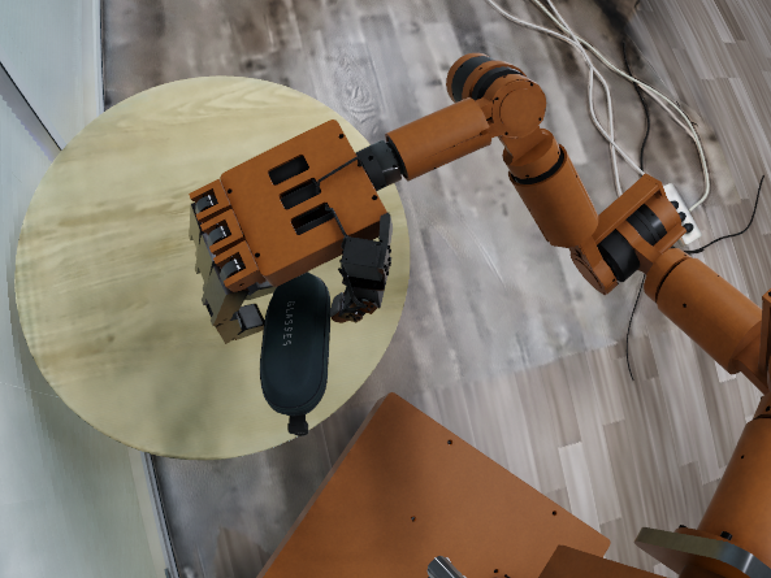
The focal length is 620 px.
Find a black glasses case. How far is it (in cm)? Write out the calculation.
Pixel: (297, 301)
Opposite edges: (261, 352), (328, 355)
Size in the image = √((328 - 261)² + (355 - 352)²) = 67 px
Real size ≈ 6.9 cm
Depth = focal length × real size / size in the image = 620 × 6.9 / 67 = 63.9 cm
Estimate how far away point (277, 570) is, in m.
1.20
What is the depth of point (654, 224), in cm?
72.0
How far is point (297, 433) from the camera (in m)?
0.61
